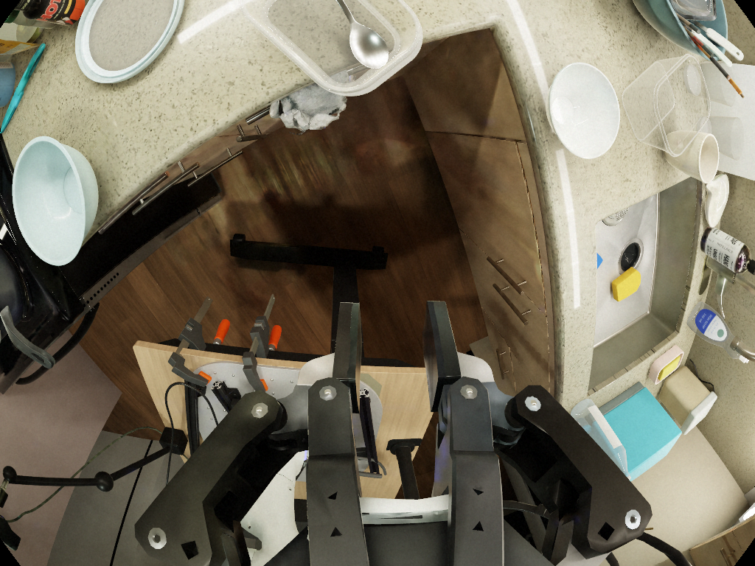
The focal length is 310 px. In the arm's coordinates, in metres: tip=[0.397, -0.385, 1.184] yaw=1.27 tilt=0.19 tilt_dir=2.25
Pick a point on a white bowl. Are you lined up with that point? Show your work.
White bowl: pixel (590, 119)
Going straight down, the gripper lands at: (347, 147)
Offset right in the picture: about 0.325 m
Offset up in the picture: about 0.122 m
Picture right, in the arm's axes = (cos(yaw), sin(yaw)) = (cos(1.27), sin(1.27)) = (0.296, 0.955)
Picture up, in the arm's axes = (-sin(yaw), cos(yaw)) = (-0.955, 0.296)
Move = offset right * picture right + offset up * picture up = 0.325 * (0.296, 0.955) + 0.122 * (-0.955, 0.296) = (-0.020, 0.346) m
New position = tip + move = (0.397, -0.385) + (-0.020, 0.346) = (0.377, -0.039) m
Length of the move = sqrt((-0.020)^2 + 0.346^2) = 0.347 m
Lined up (within 0.02 m)? 0.347 >= 0.02, so no
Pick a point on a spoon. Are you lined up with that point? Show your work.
Spoon: pixel (370, 55)
Going straight down, the gripper lands at: (347, 147)
Offset right in the picture: about 0.016 m
Offset up in the picture: about 0.164 m
Picture right, in the arm's axes = (cos(yaw), sin(yaw)) = (cos(1.27), sin(1.27)) = (0.296, 0.955)
Picture up, in the arm's axes = (-sin(yaw), cos(yaw)) = (-0.955, 0.296)
Move = offset right * picture right + offset up * picture up = 0.016 * (0.296, 0.955) + 0.164 * (-0.955, 0.296) = (-0.152, 0.064) m
New position = tip + move = (0.397, -0.385) + (-0.152, 0.064) = (0.245, -0.321) m
Length of the move = sqrt((-0.152)^2 + 0.064^2) = 0.165 m
Lined up (within 0.02 m)? 0.165 >= 0.02, so no
